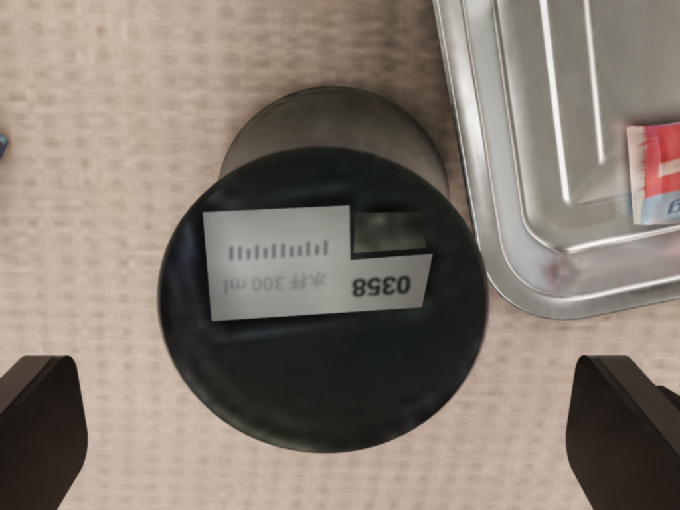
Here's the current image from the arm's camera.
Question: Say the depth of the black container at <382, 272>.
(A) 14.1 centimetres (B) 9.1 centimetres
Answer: A

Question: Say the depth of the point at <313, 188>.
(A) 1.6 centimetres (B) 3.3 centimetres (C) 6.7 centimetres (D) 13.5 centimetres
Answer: D

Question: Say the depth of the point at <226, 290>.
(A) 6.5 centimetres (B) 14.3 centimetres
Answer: B

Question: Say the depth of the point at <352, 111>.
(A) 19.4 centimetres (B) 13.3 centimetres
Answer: A

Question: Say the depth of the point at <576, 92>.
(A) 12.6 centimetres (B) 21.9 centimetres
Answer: B

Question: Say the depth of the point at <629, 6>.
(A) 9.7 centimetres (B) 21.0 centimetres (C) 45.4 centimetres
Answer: B

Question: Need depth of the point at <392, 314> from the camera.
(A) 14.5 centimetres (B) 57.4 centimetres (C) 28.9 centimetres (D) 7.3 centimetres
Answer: A

